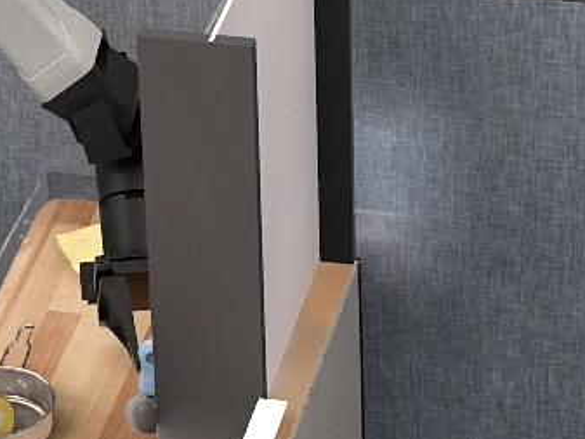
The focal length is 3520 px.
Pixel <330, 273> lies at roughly 3.04 m from the camera.
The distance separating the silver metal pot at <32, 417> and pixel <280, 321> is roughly 0.22 m.
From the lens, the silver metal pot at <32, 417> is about 2.87 m away.
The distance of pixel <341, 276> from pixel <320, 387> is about 0.12 m.
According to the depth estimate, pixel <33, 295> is 3.02 m from the camera.
